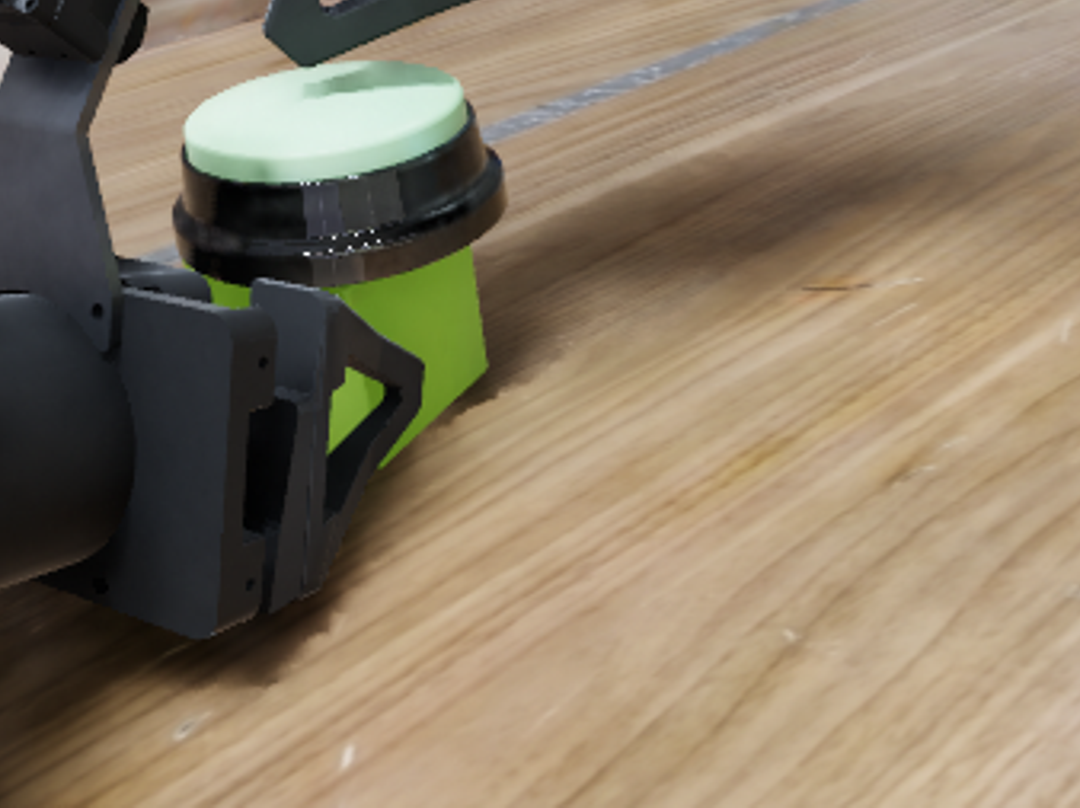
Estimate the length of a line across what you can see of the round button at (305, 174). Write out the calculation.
Actual size ≈ 8.0 cm
Endpoints: (182, 174), (504, 174)
Size in the image = 504 − 182 = 322 px
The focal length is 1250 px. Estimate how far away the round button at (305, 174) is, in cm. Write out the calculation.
Distance from the camera = focal length × actual size ÷ size in the image = 1250 × 8.0 ÷ 322 = 31.1 cm
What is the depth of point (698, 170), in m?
0.480
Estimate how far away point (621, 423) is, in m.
0.335
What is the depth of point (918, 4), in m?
0.644
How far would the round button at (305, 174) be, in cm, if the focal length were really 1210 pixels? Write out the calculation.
Distance from the camera = focal length × actual size ÷ size in the image = 1210 × 8.0 ÷ 322 = 30.1 cm
